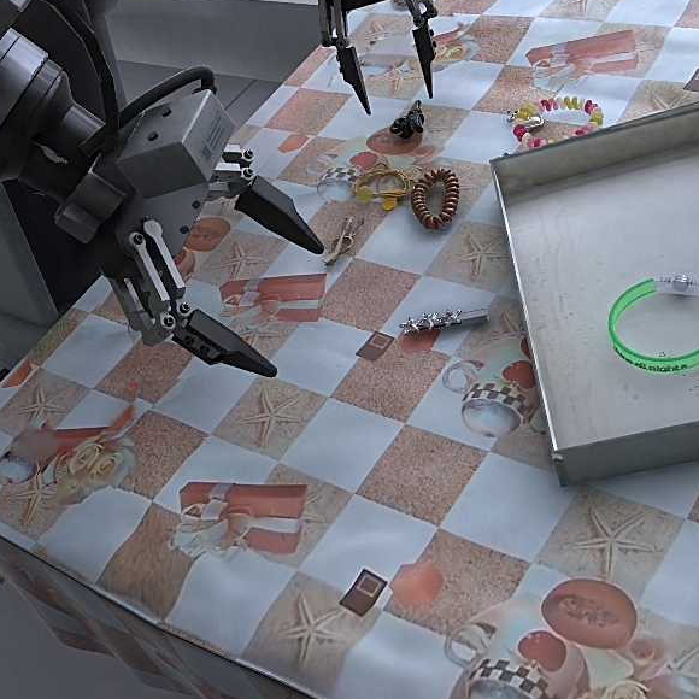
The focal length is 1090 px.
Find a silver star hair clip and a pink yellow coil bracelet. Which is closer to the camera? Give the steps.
Silver star hair clip: at (480, 315), depth ≈ 79.7 cm
Pink yellow coil bracelet: at (595, 118), depth ≈ 90.1 cm
Compare the depths: 79.7 < 90.1
Answer: silver star hair clip
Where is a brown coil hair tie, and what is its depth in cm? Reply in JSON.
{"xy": [448, 203], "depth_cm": 88.2}
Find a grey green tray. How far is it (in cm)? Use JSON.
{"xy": [693, 198], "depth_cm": 81.6}
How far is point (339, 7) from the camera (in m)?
0.924
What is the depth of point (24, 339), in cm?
129.5
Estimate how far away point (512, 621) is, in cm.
62.7
